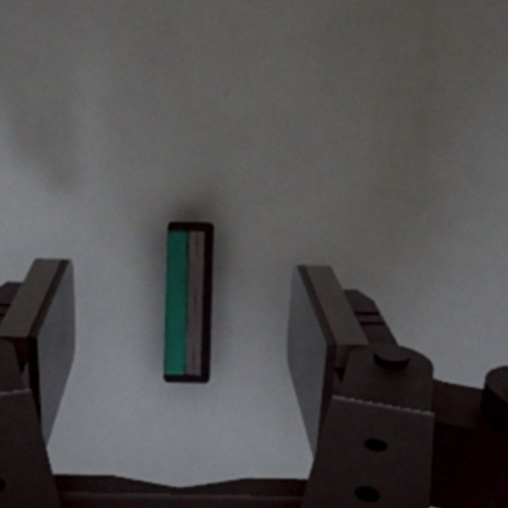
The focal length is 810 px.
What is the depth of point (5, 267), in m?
0.198
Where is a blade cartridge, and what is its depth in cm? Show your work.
Pixel: (183, 304)
Opposite edges: (186, 383), (191, 222)
Apparent size = √((191 - 186)² + (383 - 222)²) = 161 px
True size ≈ 3.9 cm
Distance = focal length · true size / apparent size = 810 · 3.9 / 161 = 19.6 cm
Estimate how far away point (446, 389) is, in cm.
12.0
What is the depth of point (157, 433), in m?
0.200
